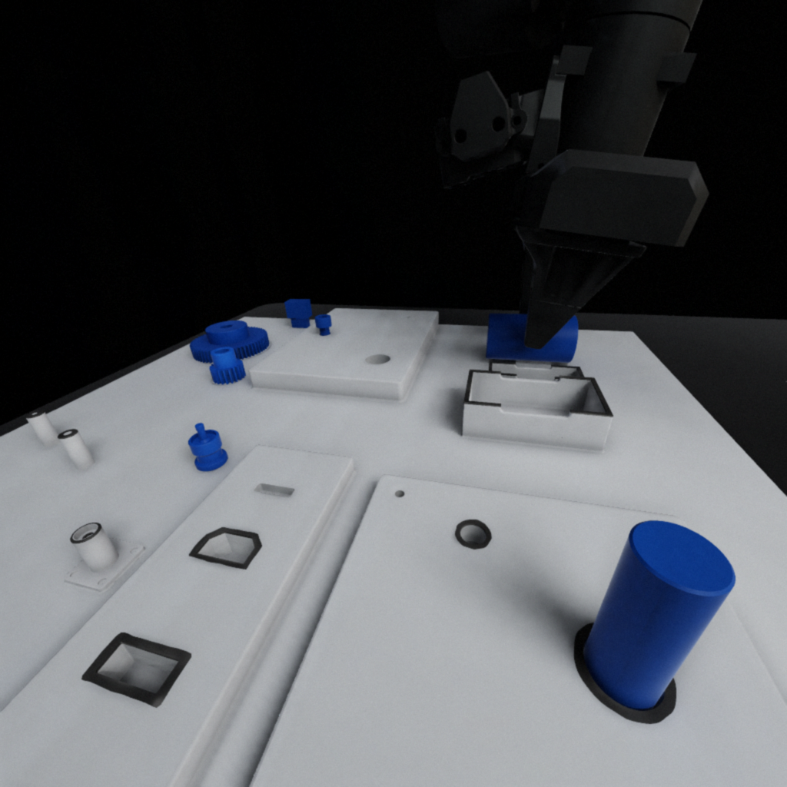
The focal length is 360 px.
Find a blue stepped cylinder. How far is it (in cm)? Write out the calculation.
Position in the image: (212, 449)
Opposite edges: (199, 423), (214, 469)
Size in pixels = sqrt((214 - 199)^2 + (469 - 423)^2) = 48 px
Physical size ≈ 2.3 cm
Depth = focal length * physical size / size in pixels = 360 * 2.3 / 48 = 17.2 cm
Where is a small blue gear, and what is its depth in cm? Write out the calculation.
Position in the image: (234, 371)
Opposite edges: (221, 347), (230, 382)
Size in pixels = sqrt((230 - 221)^2 + (382 - 347)^2) = 36 px
Physical size ≈ 2.6 cm
Depth = focal length * physical size / size in pixels = 360 * 2.6 / 36 = 26.0 cm
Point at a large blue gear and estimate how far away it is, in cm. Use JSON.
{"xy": [215, 335], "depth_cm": 29.0}
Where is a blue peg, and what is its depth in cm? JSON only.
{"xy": [671, 612], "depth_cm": 6.5}
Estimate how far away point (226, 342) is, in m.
0.293
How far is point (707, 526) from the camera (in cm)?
13.1
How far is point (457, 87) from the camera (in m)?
0.170
